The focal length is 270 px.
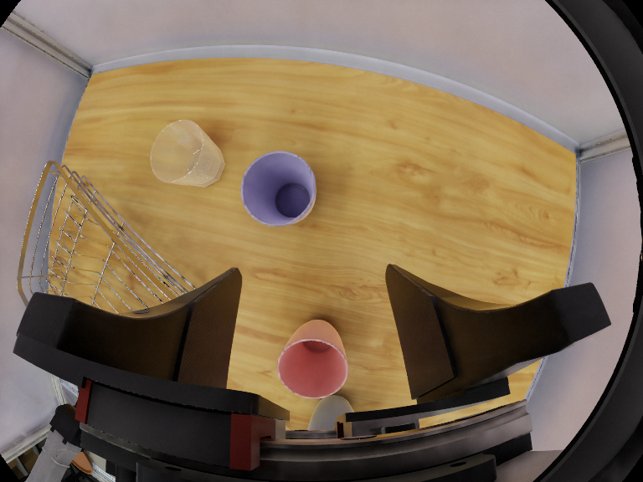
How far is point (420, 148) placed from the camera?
0.36 meters

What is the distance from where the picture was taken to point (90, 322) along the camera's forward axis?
4.0 cm

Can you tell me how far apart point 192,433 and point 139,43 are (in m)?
0.65

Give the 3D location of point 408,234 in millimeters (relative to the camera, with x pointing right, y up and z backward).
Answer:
(124, 9, -362)

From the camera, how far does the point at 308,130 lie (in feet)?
1.20

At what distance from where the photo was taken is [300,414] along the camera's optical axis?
0.38m

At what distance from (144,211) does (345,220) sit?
0.34 meters

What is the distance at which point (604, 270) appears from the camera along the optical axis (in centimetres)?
29.1

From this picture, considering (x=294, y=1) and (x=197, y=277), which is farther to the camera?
(x=197, y=277)

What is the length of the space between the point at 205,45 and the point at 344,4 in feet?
0.94

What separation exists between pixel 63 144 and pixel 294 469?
2.705 ft

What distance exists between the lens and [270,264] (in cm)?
37.2

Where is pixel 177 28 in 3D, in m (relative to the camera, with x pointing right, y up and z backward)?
(-0.257, 0.382, -0.318)

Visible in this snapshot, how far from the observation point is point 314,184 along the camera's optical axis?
26.1cm

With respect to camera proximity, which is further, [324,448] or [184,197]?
[184,197]

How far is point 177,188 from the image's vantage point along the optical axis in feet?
1.24

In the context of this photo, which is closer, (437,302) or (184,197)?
(437,302)
